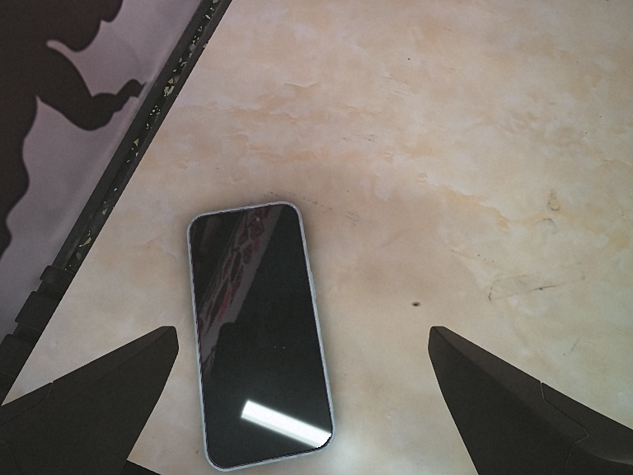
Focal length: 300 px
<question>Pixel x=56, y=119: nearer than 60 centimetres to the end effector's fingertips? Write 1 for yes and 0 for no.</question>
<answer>1</answer>
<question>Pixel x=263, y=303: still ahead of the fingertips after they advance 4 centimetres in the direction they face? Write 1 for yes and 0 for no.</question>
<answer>1</answer>
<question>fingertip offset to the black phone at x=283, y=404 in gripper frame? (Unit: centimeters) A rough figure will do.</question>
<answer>1 centimetre left / 8 centimetres down / 5 centimetres forward</answer>
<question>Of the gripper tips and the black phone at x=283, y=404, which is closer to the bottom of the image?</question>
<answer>the black phone at x=283, y=404</answer>
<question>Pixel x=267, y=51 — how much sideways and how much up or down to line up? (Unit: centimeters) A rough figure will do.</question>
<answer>3 centimetres left / 14 centimetres up</answer>
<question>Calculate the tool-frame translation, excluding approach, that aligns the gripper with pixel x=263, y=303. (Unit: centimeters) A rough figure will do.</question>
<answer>3 centimetres left / 3 centimetres down</answer>
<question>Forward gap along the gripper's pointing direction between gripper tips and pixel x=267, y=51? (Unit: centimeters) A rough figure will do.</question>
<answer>18 centimetres</answer>
